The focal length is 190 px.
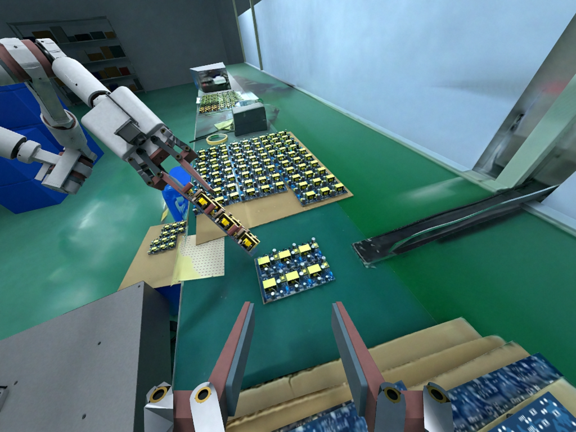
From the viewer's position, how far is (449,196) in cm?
47.9

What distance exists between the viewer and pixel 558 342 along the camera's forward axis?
257 mm

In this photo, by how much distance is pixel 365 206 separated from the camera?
1.576 feet

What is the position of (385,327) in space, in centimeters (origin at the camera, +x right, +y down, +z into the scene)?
(14.8, 16.9, 28.8)

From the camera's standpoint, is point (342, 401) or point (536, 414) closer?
point (536, 414)

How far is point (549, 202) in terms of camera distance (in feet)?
1.338

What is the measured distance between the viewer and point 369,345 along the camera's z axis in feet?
0.899

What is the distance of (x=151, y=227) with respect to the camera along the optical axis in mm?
1125

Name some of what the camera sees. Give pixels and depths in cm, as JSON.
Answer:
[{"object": "brown cardboard tray", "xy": [287, 200], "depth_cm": 51.8}, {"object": "long black bracket", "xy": [466, 215], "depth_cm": 42.0}, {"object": "circuit panel", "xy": [295, 279], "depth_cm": 33.9}, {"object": "dark grey box", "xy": [246, 121], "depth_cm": 85.7}]

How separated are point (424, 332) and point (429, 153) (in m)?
0.569

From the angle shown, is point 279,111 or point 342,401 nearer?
point 342,401

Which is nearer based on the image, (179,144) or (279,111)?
(179,144)

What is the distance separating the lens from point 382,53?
692 mm

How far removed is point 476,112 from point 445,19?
0.834 feet

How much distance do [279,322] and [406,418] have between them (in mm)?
257

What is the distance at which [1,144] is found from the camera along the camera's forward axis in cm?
44.0

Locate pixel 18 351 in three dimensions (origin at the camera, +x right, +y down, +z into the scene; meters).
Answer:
(-0.901, 0.454, 0.634)

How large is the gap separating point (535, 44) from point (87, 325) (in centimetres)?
142.8
